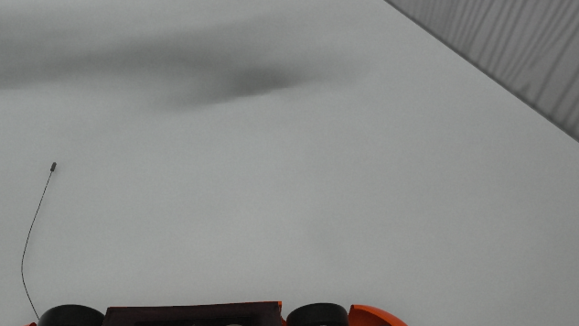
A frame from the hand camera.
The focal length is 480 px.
est. distance pixel <221, 149> to pixel <121, 113> (cm)	7.9
more distant: pixel <554, 171> or pixel <320, 271>	pixel <554, 171>
nearer of pixel <121, 113> and pixel <38, 189>	pixel <38, 189>
nearer of pixel <221, 149> and pixel <154, 57>	pixel <221, 149>
estimated depth of pixel <571, 101> (cm)	34.1
true distance pixel <38, 189> to pixel <571, 101> (cm)	35.4
